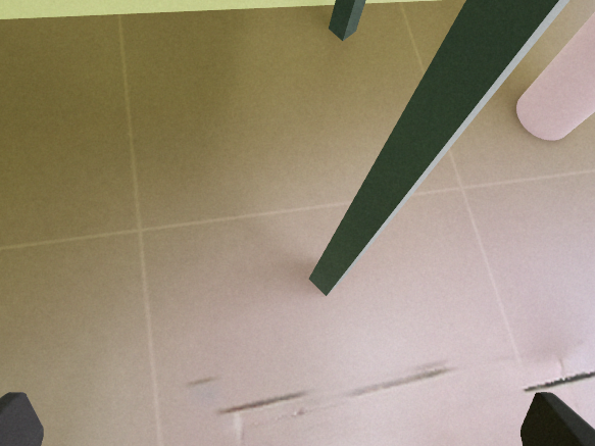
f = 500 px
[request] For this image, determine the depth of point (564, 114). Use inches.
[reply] The depth is 37.5 inches.
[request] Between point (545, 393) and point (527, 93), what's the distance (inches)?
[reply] Estimated: 41.7 inches.
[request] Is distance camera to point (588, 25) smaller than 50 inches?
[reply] yes
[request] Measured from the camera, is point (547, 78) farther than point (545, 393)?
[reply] yes
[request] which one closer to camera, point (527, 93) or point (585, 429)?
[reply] point (585, 429)
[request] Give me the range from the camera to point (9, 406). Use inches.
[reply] About 3.7 inches from the camera.
